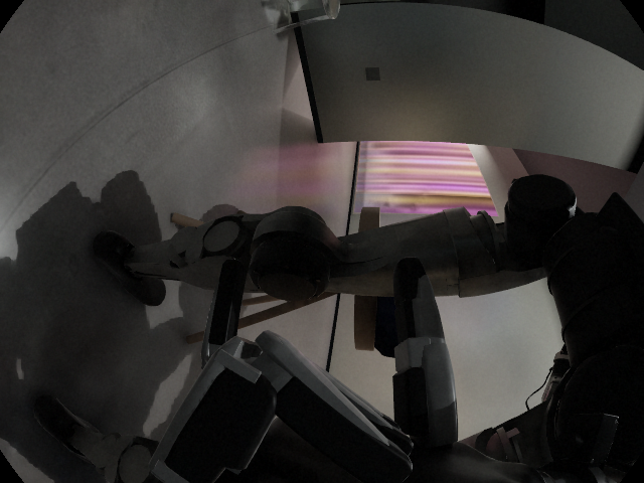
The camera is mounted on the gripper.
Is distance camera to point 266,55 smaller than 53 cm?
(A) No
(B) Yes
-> A
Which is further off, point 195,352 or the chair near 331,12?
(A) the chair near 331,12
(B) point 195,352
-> A
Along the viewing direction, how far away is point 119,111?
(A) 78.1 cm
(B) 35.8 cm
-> B
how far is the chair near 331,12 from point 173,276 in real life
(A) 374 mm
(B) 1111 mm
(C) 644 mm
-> B
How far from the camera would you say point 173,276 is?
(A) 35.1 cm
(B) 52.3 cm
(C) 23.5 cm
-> A
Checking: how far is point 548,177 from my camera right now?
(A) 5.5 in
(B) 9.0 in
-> B
